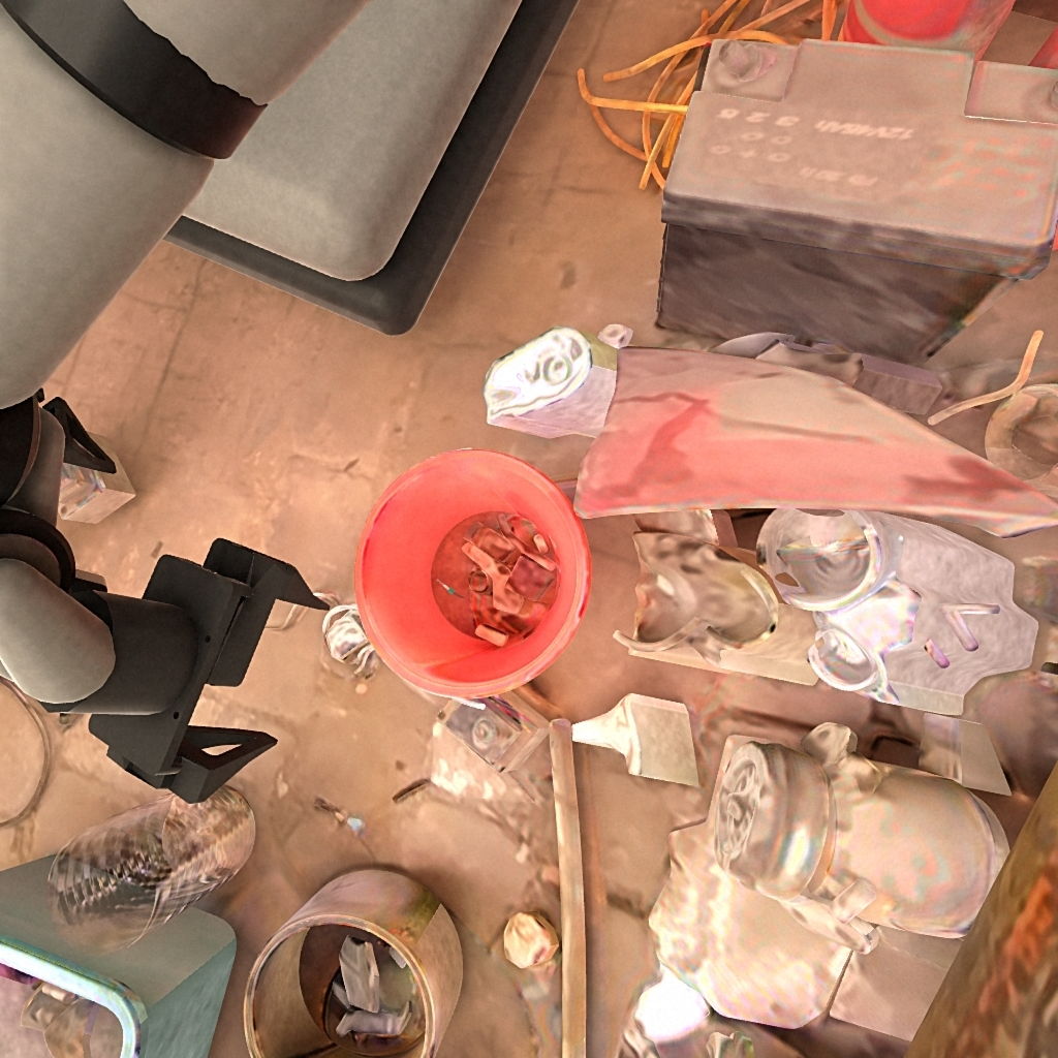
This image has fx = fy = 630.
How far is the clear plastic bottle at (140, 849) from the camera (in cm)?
50.8
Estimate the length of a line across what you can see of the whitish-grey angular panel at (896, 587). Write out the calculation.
True size ≈ 14.6 cm
Endpoints: (871, 699), (913, 519)
Apparent size = √((913 - 871)² + (699 - 519)²) = 185 px
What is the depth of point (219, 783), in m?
0.351
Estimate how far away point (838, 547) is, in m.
0.486
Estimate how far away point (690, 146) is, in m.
0.421
